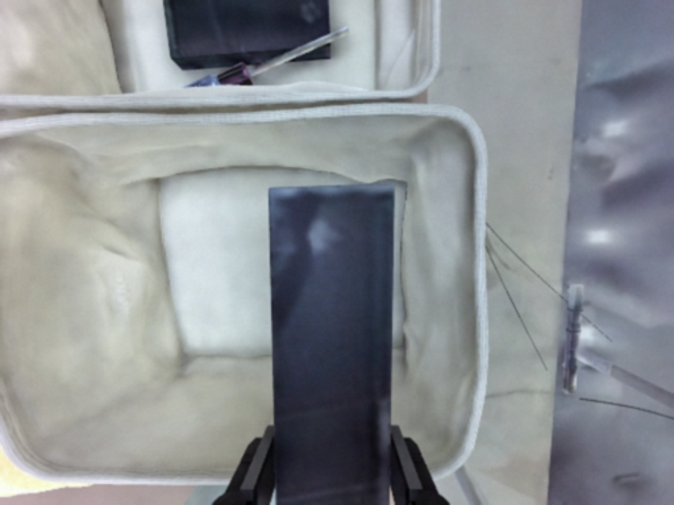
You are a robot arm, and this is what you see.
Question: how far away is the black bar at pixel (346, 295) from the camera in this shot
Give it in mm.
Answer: The camera is 102 millimeters from the black bar at pixel (346, 295).

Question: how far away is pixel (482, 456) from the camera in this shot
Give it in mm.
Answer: The camera is 1349 millimeters from pixel (482, 456).

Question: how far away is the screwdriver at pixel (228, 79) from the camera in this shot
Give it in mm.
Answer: The camera is 217 millimeters from the screwdriver at pixel (228, 79).

